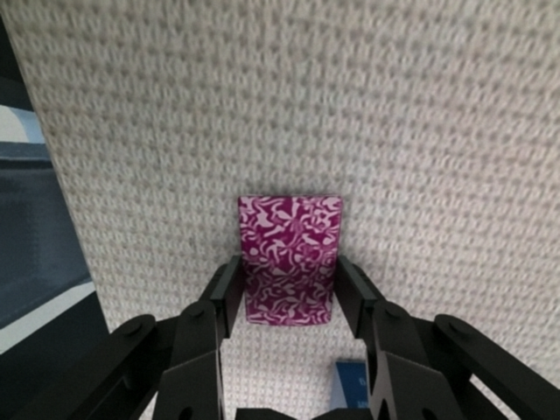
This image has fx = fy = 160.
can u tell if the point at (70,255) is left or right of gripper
Left.
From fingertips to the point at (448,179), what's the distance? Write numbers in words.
Eleven centimetres.
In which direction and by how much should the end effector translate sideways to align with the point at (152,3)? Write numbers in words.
Left seven centimetres.
